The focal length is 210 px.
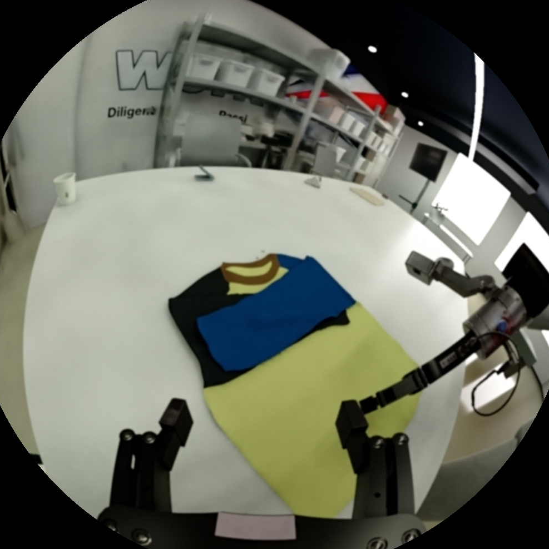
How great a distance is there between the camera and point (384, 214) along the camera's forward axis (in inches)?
46.15

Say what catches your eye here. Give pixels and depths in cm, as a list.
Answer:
- chair [203, 139]: 129.8 cm
- white cup [60, 182]: 29.7 cm

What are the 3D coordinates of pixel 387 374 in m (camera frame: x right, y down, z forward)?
(0.209, 0.182, 0.311)

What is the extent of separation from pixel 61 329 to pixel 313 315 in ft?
1.368

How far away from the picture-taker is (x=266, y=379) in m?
0.253

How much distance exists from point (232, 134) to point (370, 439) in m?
1.800

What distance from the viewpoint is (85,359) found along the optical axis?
0.176m

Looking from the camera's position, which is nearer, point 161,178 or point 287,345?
point 287,345

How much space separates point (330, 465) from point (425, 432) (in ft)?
0.720

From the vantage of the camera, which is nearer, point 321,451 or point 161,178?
point 321,451

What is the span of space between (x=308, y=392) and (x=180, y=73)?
196.3 centimetres

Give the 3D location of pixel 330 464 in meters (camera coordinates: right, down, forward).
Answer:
(0.073, 0.243, 0.180)

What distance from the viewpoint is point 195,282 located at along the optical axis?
33.0 cm

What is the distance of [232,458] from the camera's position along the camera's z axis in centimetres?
16.7

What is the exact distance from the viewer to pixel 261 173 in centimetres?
92.8

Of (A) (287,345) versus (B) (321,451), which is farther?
(A) (287,345)

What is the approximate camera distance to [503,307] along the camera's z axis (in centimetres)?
12.1

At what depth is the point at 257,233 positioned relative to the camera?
1.670 feet
